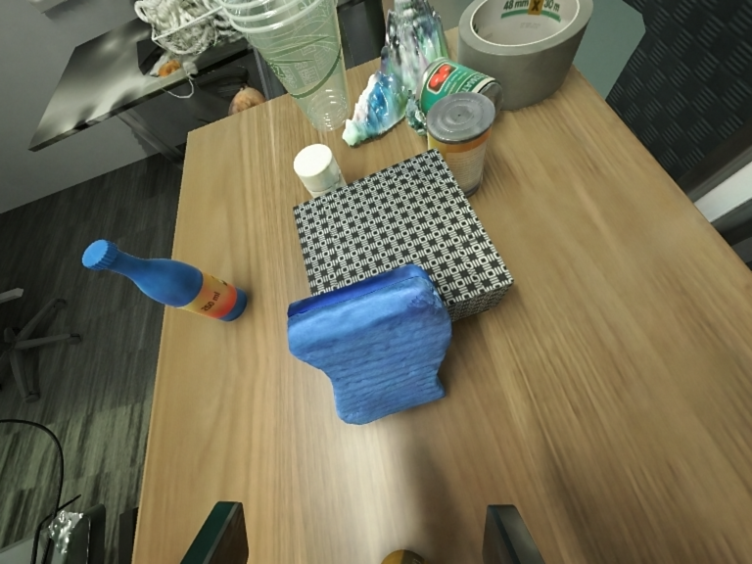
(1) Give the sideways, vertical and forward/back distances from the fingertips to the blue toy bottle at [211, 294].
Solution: left 125 millimetres, then up 32 millimetres, then forward 132 millimetres
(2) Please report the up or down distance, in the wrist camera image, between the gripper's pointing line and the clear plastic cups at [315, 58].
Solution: up 224 millimetres
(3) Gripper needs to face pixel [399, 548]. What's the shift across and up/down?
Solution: right 17 millimetres, then down 104 millimetres
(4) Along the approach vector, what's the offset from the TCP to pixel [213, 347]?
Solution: around 151 millimetres
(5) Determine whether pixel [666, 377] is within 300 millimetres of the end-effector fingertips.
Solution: yes
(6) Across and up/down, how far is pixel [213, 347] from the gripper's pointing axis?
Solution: left 142 millimetres, then down 22 millimetres
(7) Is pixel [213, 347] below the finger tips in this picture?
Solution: no
